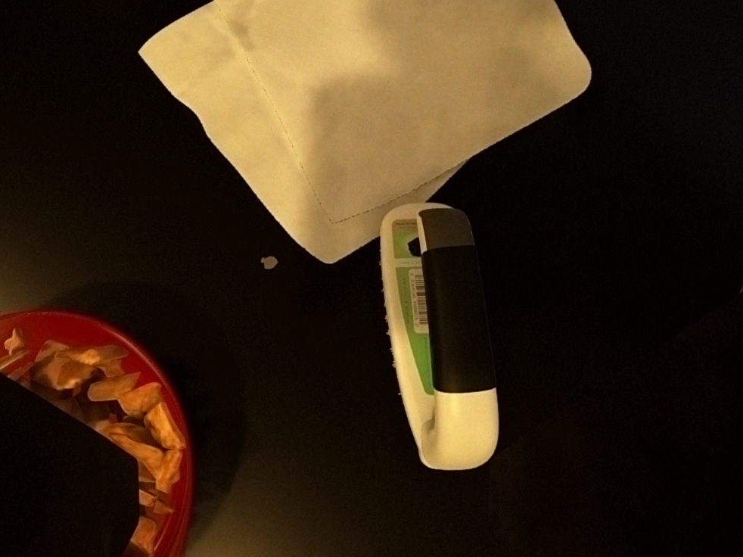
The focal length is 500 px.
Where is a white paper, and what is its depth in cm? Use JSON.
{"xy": [318, 42], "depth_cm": 28.1}
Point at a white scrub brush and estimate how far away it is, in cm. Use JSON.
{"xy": [436, 242], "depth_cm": 17.4}
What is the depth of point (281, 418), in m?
0.212
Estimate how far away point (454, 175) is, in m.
0.255
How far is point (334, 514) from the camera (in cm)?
19.9
